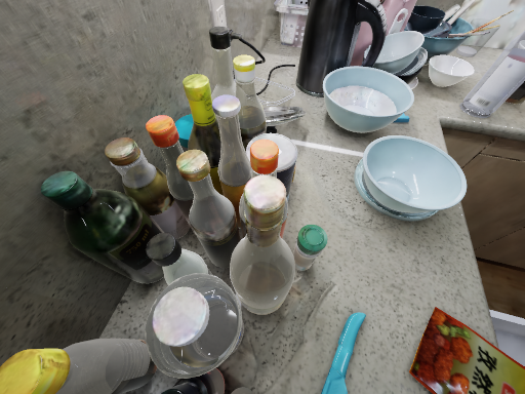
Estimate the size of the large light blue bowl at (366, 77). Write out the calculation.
Actual span ~ 20.9 cm
Edges: (324, 100), (414, 100)
Span in pixels = 414 - 324 = 90 px
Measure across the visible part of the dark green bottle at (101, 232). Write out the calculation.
Actual span ~ 8.3 cm
Edges: (89, 256), (122, 192)
Span in pixels = sqrt((122 - 89)**2 + (256 - 192)**2) = 72 px
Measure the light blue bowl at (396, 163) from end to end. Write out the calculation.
Actual span ~ 18.9 cm
Edges: (364, 174), (464, 174)
Span in pixels = 464 - 364 = 100 px
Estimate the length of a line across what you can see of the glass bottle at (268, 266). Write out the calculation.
Actual span ~ 7.7 cm
Edges: (230, 258), (295, 272)
Span in pixels = sqrt((295 - 230)**2 + (272 - 258)**2) = 66 px
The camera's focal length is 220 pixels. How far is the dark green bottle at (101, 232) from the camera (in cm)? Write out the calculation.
Distance from the camera = focal length * actual span / span in pixels = 220 * 8.3 / 72 = 25.4 cm
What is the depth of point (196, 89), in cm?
25.8
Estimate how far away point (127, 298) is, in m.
0.372
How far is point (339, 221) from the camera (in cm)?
45.6
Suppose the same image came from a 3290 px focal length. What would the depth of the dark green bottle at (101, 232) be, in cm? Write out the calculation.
Distance from the camera = focal length * actual span / span in pixels = 3290 * 8.3 / 72 = 379.3 cm
